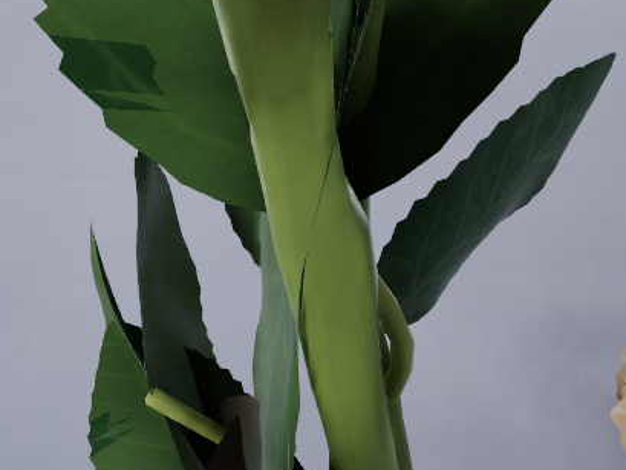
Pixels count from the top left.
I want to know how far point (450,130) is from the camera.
4.0 cm.
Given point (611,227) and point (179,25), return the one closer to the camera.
Point (179,25).
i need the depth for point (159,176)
10.8 cm.
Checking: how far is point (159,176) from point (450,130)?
7.6 cm.
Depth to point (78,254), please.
56.3 cm.
